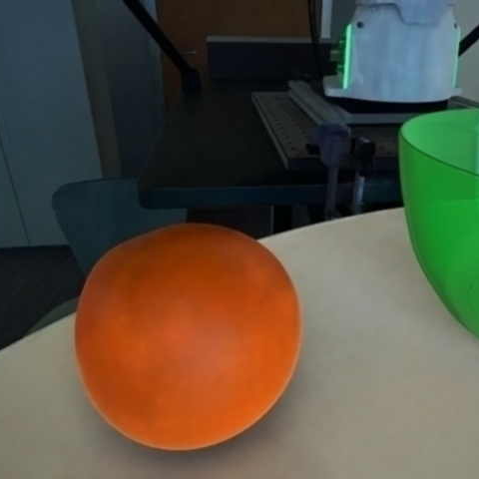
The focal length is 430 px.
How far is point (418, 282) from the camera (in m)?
0.238
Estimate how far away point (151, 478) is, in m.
0.136
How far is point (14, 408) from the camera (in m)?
0.159
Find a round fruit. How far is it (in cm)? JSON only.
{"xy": [190, 330], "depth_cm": 11.1}
